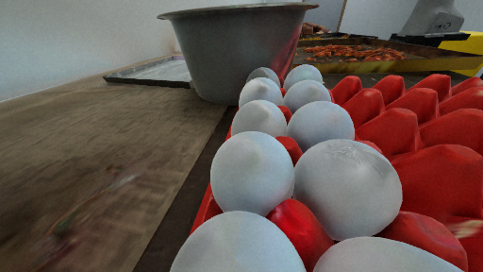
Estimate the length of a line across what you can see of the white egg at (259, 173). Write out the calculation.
Real size ~ 3.9 cm
Endpoints: (211, 168), (295, 178)
Size in pixels = sqrt((295 - 211)**2 + (178 - 168)**2) = 85 px
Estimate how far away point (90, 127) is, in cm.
22.4
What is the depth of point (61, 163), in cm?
16.1
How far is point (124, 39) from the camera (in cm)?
75.2
